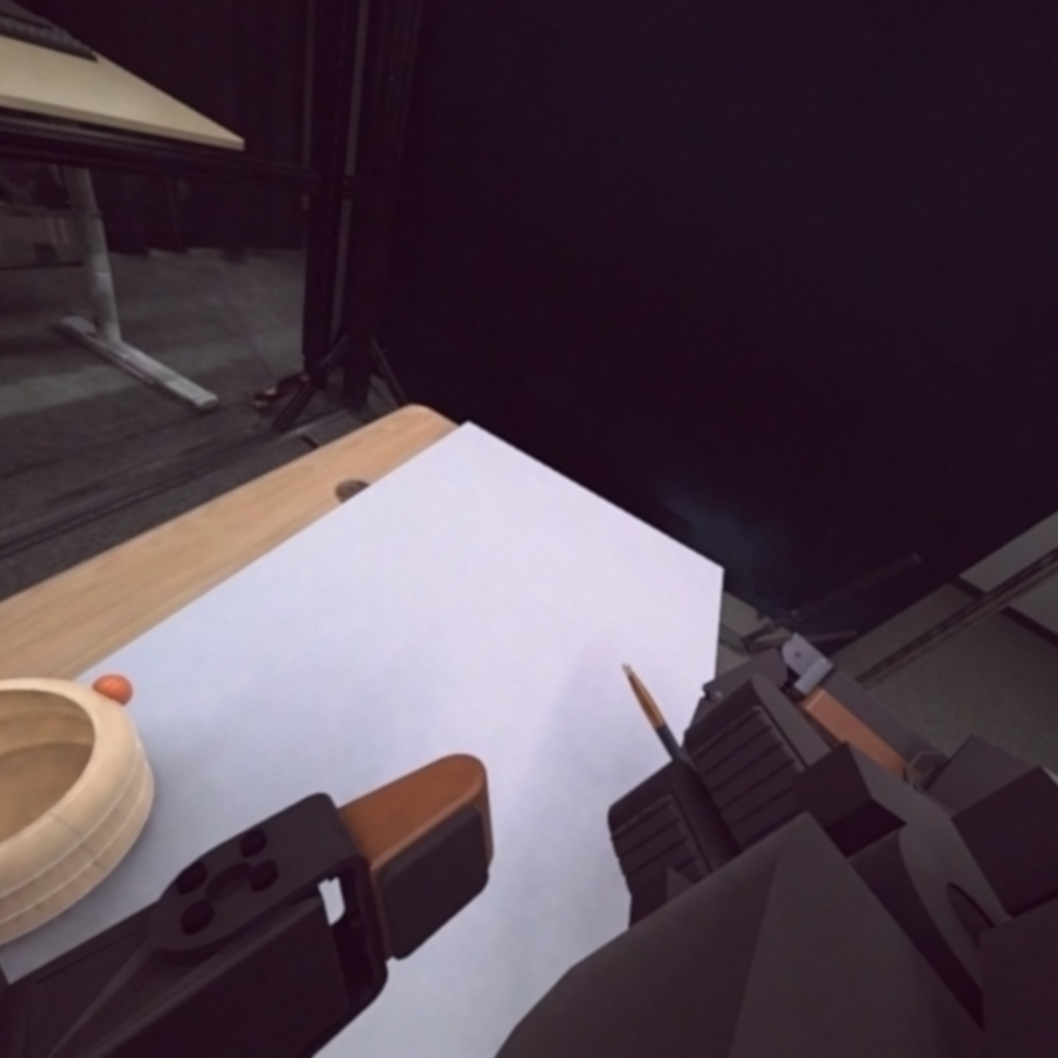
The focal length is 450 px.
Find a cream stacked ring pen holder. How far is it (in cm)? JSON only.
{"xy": [57, 787], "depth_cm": 27.0}
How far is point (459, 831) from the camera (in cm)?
9.0
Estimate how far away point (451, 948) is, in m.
0.297
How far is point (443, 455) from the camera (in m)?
0.664
